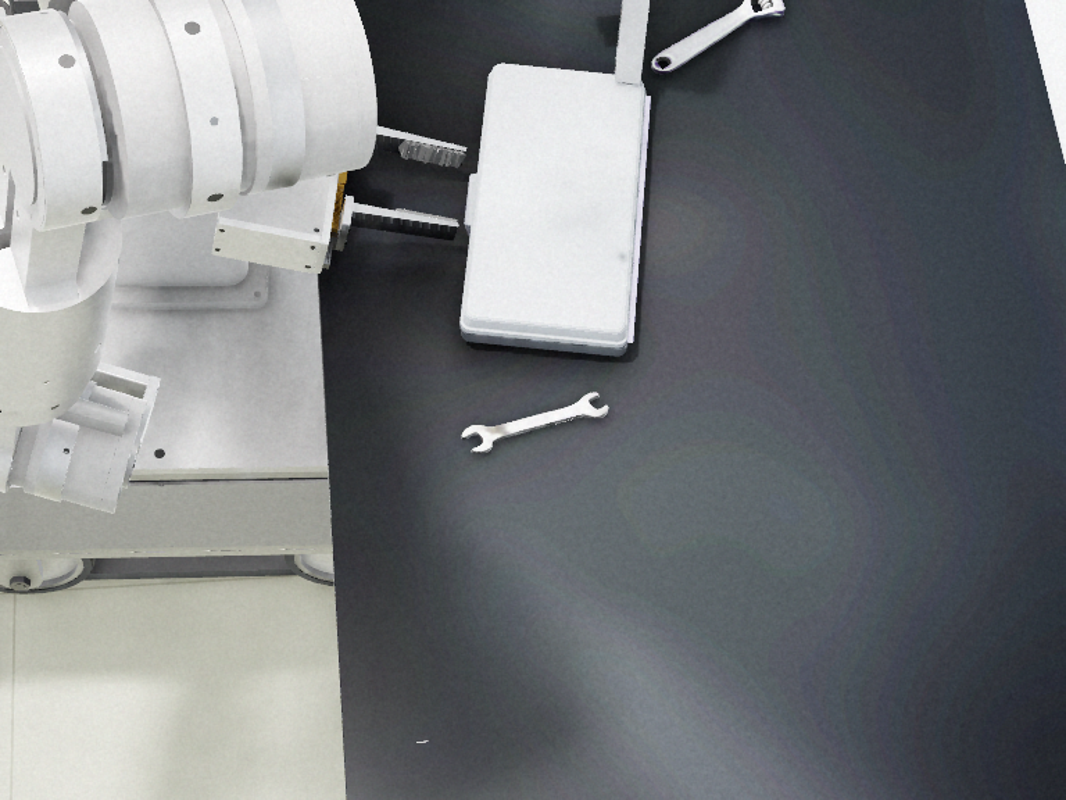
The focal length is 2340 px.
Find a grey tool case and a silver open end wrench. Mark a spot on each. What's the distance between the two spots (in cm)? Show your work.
Grey tool case: pixel (562, 220), depth ≈ 177.4 cm
Silver open end wrench: pixel (558, 417), depth ≈ 172.6 cm
Offset in the image plane ≈ 14.9 cm
Depth offset = 177.4 − 172.6 = 4.8 cm
Total distance = √(offset in the image plane² + depth offset²) = √(14.9² + 4.8²) = 15.7 cm
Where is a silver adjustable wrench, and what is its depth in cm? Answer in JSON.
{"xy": [696, 46], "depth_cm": 190.5}
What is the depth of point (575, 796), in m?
1.59
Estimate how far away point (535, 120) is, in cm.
181.9
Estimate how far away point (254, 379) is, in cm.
208.4
